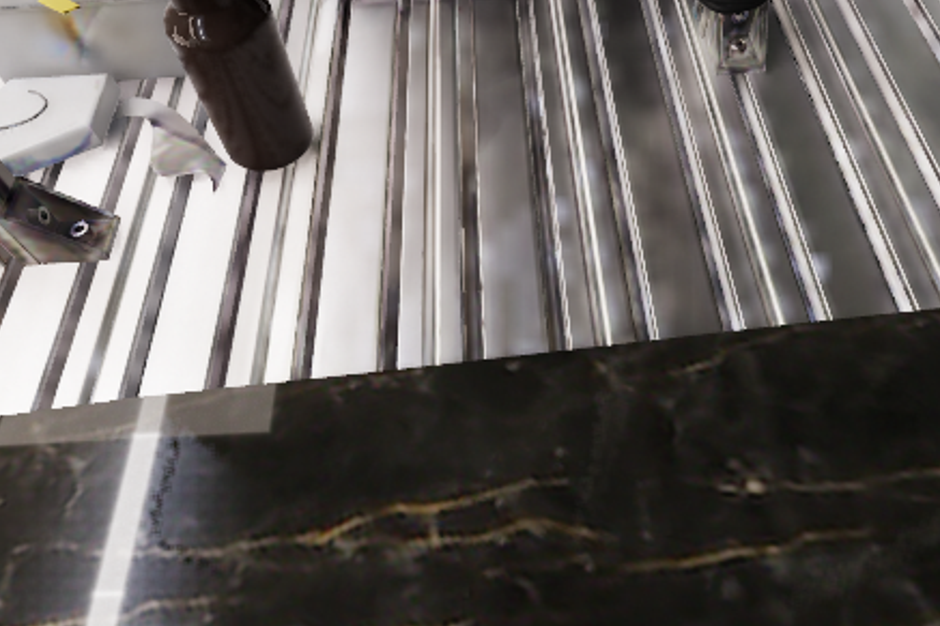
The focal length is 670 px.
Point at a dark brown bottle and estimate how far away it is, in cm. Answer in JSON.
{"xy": [237, 95], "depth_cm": 33.1}
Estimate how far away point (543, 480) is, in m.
0.28
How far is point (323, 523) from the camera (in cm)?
27.5
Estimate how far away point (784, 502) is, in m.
0.27
